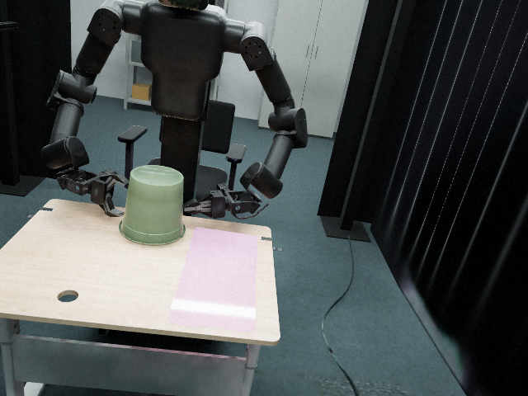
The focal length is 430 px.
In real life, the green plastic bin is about 0.27 m long.
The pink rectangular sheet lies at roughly 1.35 m from the camera.
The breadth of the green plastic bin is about 0.18 m.
